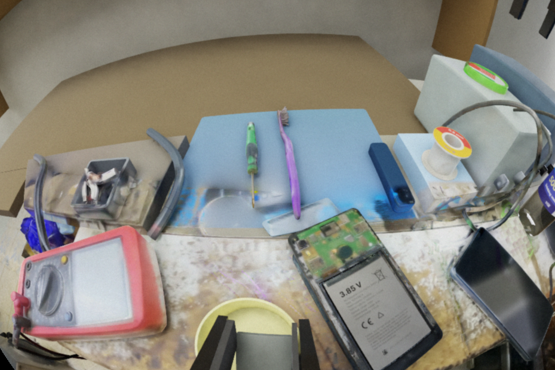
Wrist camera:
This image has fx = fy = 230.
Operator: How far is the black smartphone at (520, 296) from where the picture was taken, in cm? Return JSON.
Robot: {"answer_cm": 12.8}
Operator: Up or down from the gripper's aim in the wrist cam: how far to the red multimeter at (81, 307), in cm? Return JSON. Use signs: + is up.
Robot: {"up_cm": -4.2}
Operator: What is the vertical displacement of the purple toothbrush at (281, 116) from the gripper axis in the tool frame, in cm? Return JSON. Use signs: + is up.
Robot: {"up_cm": 12.2}
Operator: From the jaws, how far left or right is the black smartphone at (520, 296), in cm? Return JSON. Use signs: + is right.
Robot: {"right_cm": 24.9}
